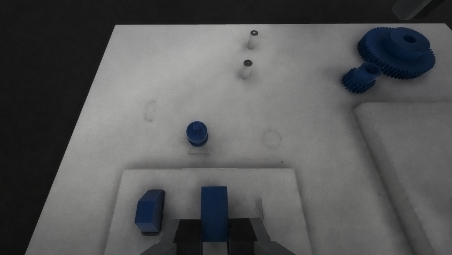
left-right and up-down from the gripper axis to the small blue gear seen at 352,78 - Right by 0.122 metres / up by 0.087 metres.
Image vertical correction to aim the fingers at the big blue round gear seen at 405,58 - Up.
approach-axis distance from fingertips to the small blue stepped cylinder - 0.030 metres.
